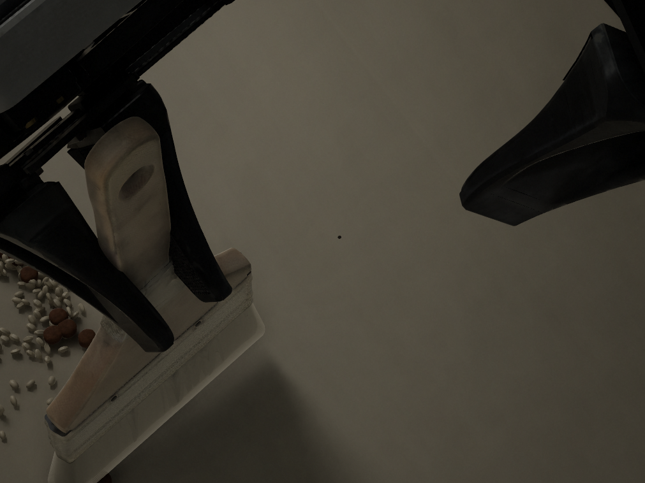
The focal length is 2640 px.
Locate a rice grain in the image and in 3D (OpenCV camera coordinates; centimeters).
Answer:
[60, 290], at (-10.2, 1.9, 102.9)

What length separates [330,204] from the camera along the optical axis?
1052 millimetres

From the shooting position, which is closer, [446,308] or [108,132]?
[108,132]

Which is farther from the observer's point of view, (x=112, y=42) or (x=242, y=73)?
(x=242, y=73)

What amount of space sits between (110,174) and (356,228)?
0.271m

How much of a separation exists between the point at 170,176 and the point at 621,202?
258 mm

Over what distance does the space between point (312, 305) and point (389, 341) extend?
34 millimetres

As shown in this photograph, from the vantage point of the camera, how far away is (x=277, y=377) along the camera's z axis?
3.315 feet

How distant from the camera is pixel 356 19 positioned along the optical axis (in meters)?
1.101

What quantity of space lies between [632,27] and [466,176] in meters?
0.420

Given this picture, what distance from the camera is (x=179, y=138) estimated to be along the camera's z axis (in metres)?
1.070

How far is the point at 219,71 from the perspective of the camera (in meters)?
1.088

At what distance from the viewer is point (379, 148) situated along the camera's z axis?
3.498 ft

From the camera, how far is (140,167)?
809 millimetres

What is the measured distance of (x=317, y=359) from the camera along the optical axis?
39.93 inches

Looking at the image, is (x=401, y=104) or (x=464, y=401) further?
(x=401, y=104)

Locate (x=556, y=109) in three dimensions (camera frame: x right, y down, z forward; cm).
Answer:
(5.9, -3.3, 66.2)

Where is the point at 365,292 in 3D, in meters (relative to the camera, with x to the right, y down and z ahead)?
(0.017, 0.020, 1.030)
